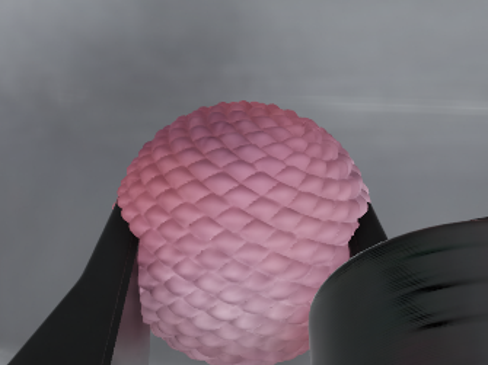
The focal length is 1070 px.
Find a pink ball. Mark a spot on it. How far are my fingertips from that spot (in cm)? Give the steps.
Where the fingertips would meet: pixel (250, 197), depth ≈ 17.3 cm
Pink ball: pixel (222, 204), depth ≈ 14.7 cm
Ahead = object depth - fingertip depth = 14.7 - 17.3 = -2.6 cm
Right of the fingertips ≈ -0.4 cm
Down from the fingertips ≈ -0.2 cm
Straight-line distance = √(ahead² + right² + down²) = √((-2.6)² + (-0.4)² + (-0.2)²) = 2.6 cm
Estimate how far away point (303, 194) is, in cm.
14.9
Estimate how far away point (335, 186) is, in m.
0.152
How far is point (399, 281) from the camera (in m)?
0.063
